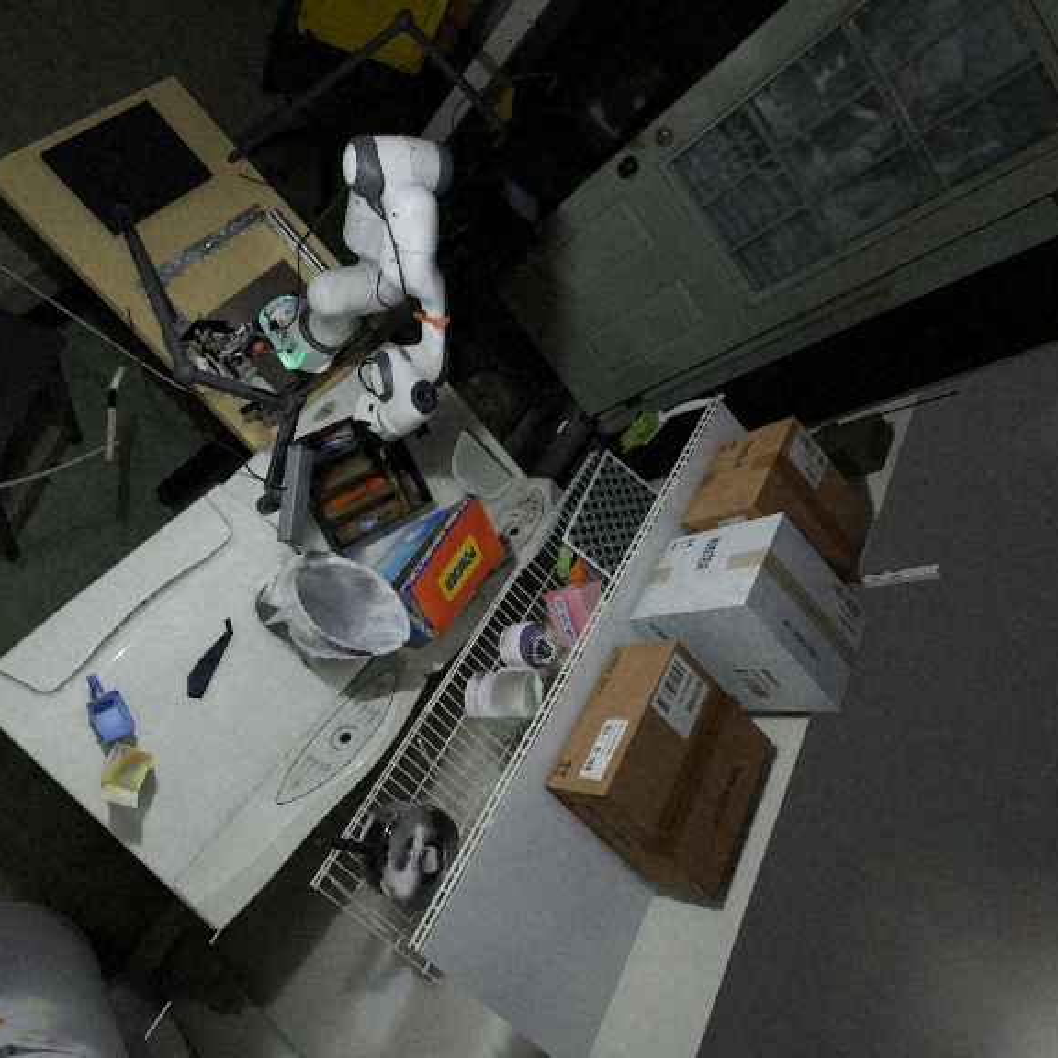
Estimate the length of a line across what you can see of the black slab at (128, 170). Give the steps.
Physical size ≈ 25.1 cm
Edge pixels: (100, 123), (154, 212)
Size in the image = √((154 − 100)² + (212 − 123)²) = 104 px
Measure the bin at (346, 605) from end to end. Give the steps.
Physical size ≈ 30.4 cm
Edge pixels: (274, 575), (401, 646)
Size in the image = √((401 − 274)² + (646 − 575)²) = 145 px
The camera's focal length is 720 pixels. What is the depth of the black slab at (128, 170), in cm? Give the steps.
Distance from the camera = focal length × physical size / size in the image = 720 × 25.1 / 104 = 173.8 cm
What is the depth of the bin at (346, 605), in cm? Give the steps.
Distance from the camera = focal length × physical size / size in the image = 720 × 30.4 / 145 = 151.0 cm
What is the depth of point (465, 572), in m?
1.590
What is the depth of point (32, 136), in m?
2.549
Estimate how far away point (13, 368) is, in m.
1.709
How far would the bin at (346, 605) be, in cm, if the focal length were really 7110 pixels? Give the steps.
Distance from the camera = focal length × physical size / size in the image = 7110 × 30.4 / 145 = 1490.6 cm
